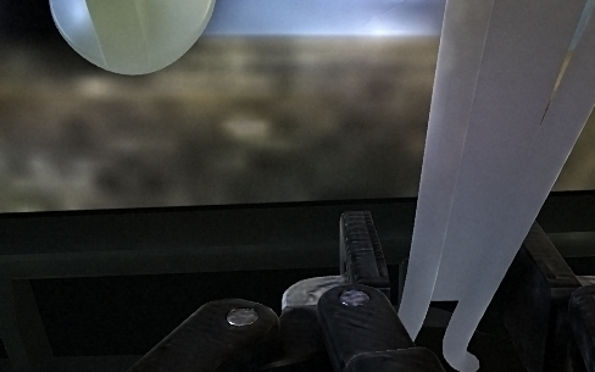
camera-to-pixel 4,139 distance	9.3 inches
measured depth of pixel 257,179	9.8 inches
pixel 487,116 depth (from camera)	4.5 inches
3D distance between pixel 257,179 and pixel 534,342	4.9 inches
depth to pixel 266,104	9.1 inches
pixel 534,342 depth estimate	5.6 inches
